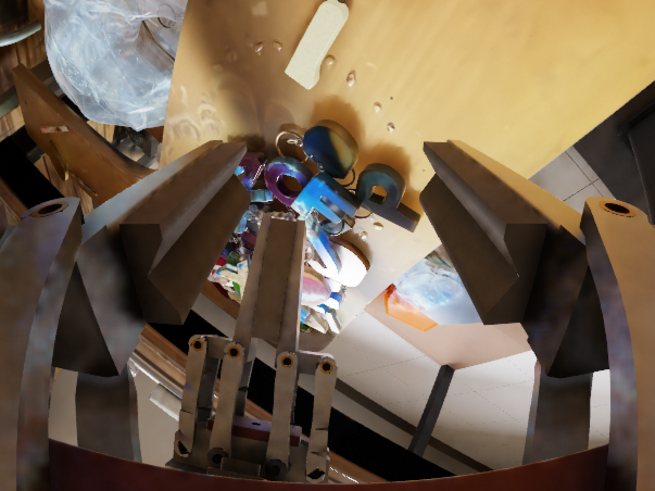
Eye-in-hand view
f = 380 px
[request] How much space is there between your fingertips and the surface at (x=291, y=260)? No need to be exact.
[reply] 8 cm.
[request] How far do you have to raise or lower the gripper, in its own frame, to point straight at the surface at (x=248, y=213)? No need to be exact.
[reply] 9 cm down.
[request] How far does the surface at (x=402, y=223) sit from the gripper fingertips? No need to be exact.
[reply] 14 cm.
[request] The surface at (x=248, y=213) on the left side of the tool? True or false?
[reply] True.
[request] After a 30 cm push forward along its pointing axis, is the end effector still shy of the surface at (x=248, y=213)? True or false?
[reply] False.
